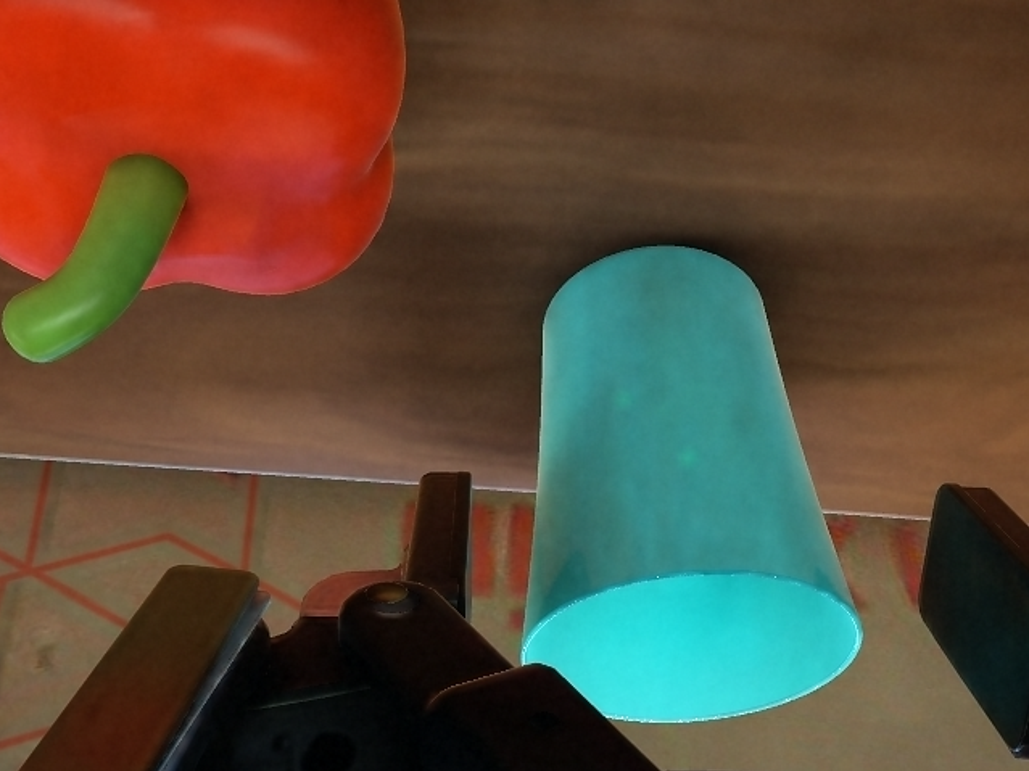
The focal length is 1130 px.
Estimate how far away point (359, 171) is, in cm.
10.8
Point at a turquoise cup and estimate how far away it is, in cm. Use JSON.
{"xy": [641, 391], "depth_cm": 16.6}
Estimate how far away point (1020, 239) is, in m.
0.186
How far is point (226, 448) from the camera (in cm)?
23.1
